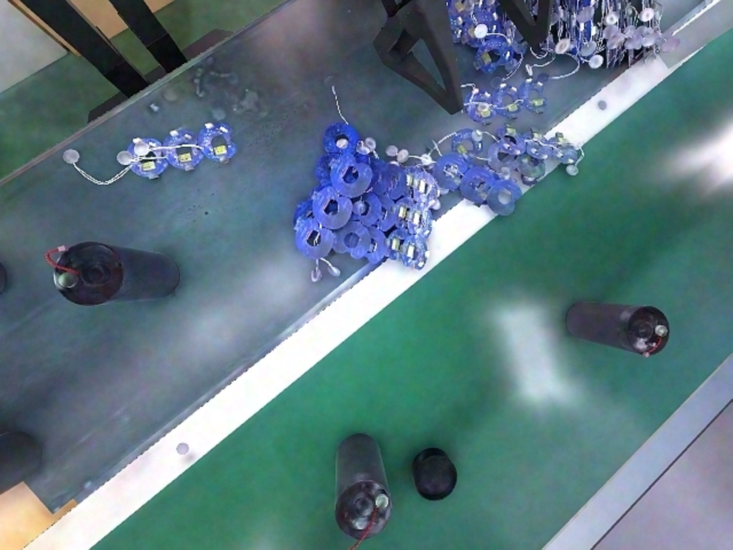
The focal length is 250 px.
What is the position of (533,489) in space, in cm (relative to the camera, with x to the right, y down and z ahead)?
(24.1, 31.1, 35.5)

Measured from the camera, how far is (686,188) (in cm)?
39.7

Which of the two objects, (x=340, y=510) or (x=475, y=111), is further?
(x=475, y=111)

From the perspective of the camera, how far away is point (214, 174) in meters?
0.32

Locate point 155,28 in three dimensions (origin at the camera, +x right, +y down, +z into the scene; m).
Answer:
(-0.388, -0.453, 0.451)

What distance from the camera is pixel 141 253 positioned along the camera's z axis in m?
0.26

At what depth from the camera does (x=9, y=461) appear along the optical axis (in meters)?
0.26

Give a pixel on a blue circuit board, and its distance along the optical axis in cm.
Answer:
[218,154], 31.3 cm

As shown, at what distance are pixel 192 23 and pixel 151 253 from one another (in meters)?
1.39

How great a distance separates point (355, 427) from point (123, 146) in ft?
1.53

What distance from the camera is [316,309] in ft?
1.07

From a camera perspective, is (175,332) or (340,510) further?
(175,332)

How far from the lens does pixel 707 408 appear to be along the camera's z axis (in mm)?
386

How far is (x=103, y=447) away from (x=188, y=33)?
1509mm

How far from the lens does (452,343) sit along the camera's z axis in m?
0.35

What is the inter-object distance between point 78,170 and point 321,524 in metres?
0.54

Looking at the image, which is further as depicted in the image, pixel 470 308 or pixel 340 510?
pixel 470 308

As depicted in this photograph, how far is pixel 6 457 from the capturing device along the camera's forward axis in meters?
0.26
